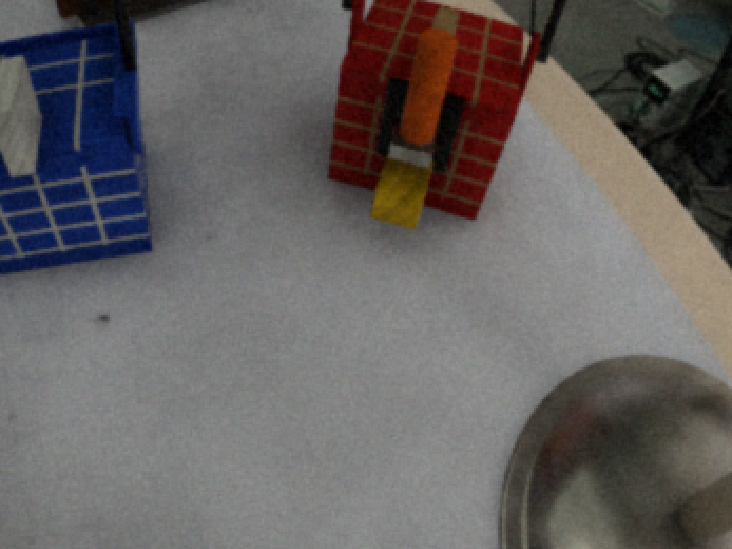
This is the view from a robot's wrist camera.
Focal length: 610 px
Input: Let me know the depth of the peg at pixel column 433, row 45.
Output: Looks like 7.4 inches.
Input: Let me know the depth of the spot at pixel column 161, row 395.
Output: Looks like 8.0 inches.
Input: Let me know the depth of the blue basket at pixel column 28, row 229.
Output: Looks like 8.1 inches.
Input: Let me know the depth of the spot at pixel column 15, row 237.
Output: Looks like 8.2 inches.
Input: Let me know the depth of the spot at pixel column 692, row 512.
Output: Looks like 7.1 inches.
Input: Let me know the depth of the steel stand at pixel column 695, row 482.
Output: Looks like 7.7 inches.
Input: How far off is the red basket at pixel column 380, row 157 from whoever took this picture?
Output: Roughly 10.2 inches from the viewpoint.
